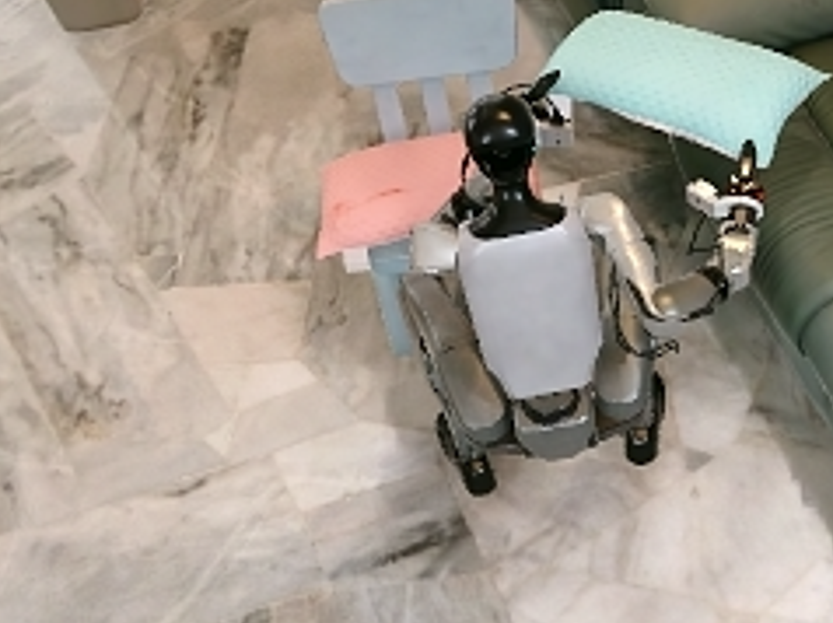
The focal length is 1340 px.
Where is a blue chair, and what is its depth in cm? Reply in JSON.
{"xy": [428, 19], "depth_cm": 254.6}
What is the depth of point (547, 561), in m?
2.399
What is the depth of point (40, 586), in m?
2.508
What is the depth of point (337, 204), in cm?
258.5
